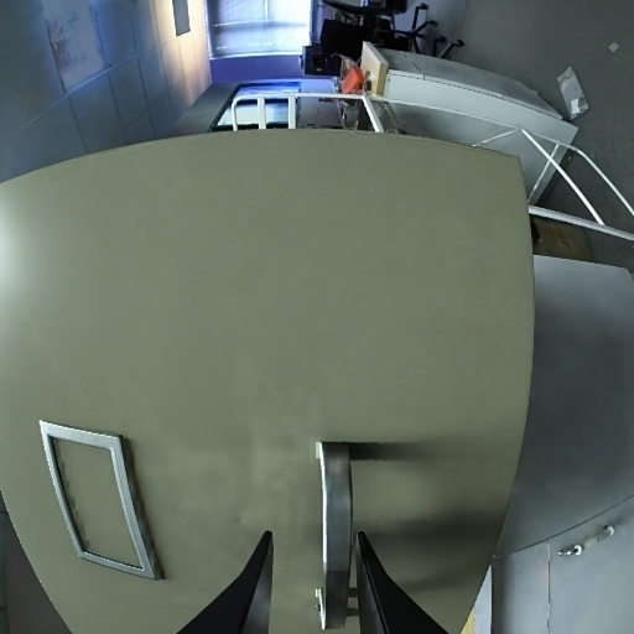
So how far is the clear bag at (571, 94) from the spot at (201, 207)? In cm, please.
163.6 cm

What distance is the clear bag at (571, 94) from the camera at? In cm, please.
83.8 cm

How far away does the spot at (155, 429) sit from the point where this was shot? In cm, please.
11.6 cm

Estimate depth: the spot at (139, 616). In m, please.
0.116 m

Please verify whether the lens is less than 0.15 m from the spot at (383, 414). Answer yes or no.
Yes

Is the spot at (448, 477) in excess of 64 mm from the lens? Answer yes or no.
Yes

